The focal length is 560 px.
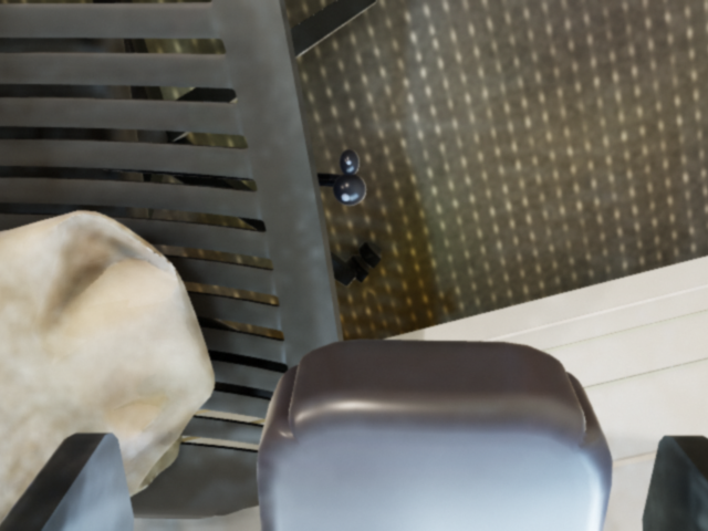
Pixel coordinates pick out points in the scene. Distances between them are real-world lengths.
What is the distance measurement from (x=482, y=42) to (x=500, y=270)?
1.016 feet

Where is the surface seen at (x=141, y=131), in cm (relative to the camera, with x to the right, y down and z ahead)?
(-21.0, -13.2, 55.6)

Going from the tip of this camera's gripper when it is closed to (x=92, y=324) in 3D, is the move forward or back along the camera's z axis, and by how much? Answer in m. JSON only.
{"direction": "forward", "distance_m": 0.214}

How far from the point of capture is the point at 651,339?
1.740ft

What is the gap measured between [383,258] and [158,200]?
1.529 ft

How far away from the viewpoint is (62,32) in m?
0.318

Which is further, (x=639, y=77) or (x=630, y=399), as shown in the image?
(x=639, y=77)

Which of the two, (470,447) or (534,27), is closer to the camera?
(470,447)

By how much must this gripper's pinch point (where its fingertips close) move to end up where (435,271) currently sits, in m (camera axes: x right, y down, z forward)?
(0.111, -0.022, 0.699)

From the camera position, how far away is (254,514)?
469 mm

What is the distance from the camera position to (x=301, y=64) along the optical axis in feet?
2.329

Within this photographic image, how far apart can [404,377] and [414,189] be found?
2.305 ft

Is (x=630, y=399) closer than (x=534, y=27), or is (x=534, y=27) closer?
(x=630, y=399)

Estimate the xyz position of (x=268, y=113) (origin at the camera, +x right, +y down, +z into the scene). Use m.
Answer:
(-0.047, -0.083, 0.307)

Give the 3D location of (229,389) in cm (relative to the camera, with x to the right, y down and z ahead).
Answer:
(-9.3, 9.3, 42.0)

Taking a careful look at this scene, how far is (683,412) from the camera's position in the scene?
42.9cm

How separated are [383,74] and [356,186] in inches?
17.31

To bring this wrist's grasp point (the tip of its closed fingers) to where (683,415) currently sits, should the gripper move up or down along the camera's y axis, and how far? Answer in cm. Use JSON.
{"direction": "down", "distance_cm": 8.4}

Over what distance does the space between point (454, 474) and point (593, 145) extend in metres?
0.766

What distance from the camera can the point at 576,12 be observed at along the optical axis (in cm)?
69.8

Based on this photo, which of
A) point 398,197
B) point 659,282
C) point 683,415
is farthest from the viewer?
point 398,197

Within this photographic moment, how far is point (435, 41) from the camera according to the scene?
2.324 ft

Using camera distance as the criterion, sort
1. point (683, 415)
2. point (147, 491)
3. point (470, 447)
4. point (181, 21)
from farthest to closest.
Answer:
point (147, 491) > point (683, 415) > point (181, 21) > point (470, 447)

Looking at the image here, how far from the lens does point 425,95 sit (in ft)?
2.388

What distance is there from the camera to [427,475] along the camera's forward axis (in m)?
0.075

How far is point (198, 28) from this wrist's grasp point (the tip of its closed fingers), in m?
0.266

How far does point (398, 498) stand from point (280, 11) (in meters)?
0.267
